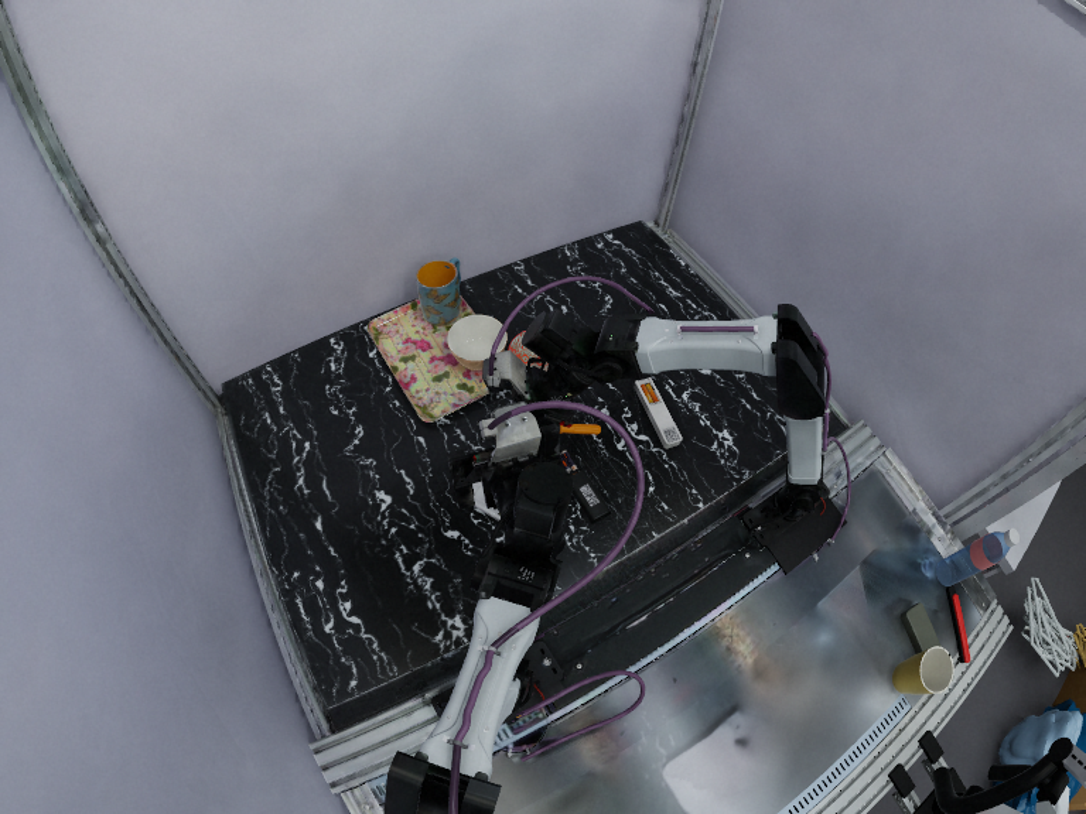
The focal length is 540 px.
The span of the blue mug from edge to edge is 3.2 in.
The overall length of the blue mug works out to 5.3 in.
